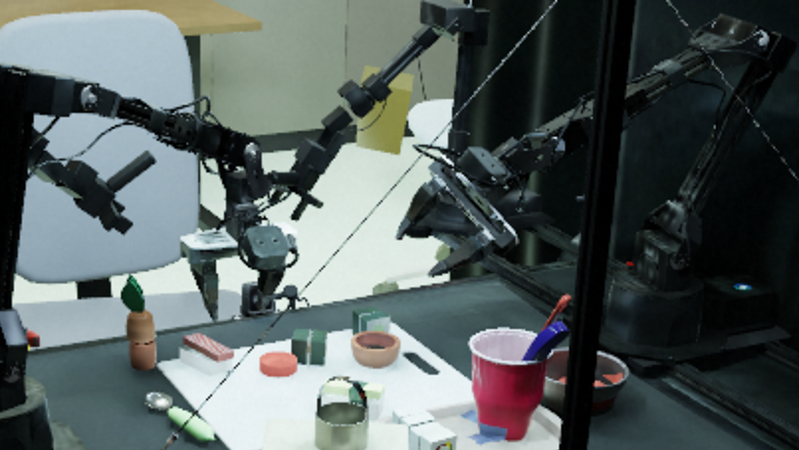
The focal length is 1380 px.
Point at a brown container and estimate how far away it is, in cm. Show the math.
Location: (363, 349)
Opposite edges: (350, 349), (400, 349)
Size in pixels = 400 − 350 = 50 px
Actual size ≈ 6.6 cm
Distance = focal length × actual size ÷ size in pixels = 1380 × 6.6 ÷ 50 = 182.2 cm
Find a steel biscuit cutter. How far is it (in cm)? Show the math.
Location: (338, 431)
Opposite edges: (315, 415), (368, 415)
Size in pixels = 368 − 315 = 53 px
Actual size ≈ 5.6 cm
Distance = focal length × actual size ÷ size in pixels = 1380 × 5.6 ÷ 53 = 145.8 cm
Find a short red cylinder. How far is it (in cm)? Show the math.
Location: (284, 365)
Opposite edges: (259, 364), (297, 364)
Size in pixels = 297 − 259 = 38 px
Actual size ≈ 4.9 cm
Distance = focal length × actual size ÷ size in pixels = 1380 × 4.9 ÷ 38 = 177.9 cm
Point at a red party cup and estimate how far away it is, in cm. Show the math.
Location: (498, 411)
Opposite edges: (499, 441), (513, 329)
Size in pixels = √((513 − 499)² + (441 − 329)²) = 113 px
Actual size ≈ 14.0 cm
Distance = focal length × actual size ÷ size in pixels = 1380 × 14.0 ÷ 113 = 171.0 cm
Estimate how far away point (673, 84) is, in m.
1.79
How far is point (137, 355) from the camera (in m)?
1.82
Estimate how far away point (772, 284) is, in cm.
199.3
